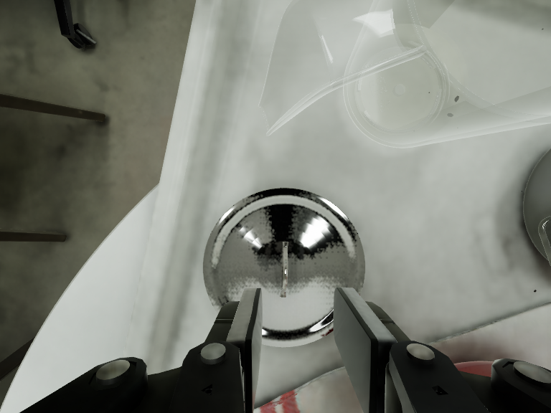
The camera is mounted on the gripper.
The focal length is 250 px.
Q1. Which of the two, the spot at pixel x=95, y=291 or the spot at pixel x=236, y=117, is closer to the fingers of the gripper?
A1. The spot at pixel x=236, y=117

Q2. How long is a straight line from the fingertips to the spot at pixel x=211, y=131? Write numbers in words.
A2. One hundred four millimetres

